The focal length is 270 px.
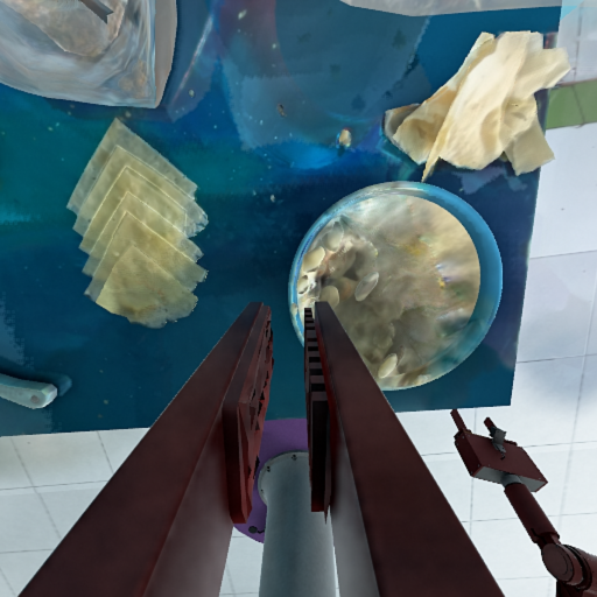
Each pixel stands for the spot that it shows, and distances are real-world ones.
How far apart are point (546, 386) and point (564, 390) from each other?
7.7 centimetres

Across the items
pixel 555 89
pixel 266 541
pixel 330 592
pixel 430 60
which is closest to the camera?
pixel 430 60

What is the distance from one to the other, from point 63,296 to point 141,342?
0.069 meters

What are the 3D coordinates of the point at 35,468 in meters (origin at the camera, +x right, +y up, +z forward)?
(-1.209, -0.780, 1.228)

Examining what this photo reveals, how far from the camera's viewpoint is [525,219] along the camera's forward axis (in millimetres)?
188

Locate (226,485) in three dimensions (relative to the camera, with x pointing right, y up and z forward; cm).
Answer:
(-1.0, -2.5, 3.6)

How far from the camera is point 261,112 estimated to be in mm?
176

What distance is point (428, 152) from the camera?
0.174 meters

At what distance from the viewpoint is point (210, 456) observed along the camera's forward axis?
29 millimetres

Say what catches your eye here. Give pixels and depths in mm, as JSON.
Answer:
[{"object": "fanned pale yellow sheets", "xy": [145, 300], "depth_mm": 209}, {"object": "kitchen knife", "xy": [11, 391], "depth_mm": 220}]

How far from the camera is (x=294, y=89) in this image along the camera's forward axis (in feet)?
0.564

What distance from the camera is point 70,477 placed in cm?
123.7

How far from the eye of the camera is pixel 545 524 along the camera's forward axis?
1.625 feet

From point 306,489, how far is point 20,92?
84.9cm

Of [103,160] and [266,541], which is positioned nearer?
[103,160]

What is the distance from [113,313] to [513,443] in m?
0.892

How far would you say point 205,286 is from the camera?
20.7 cm
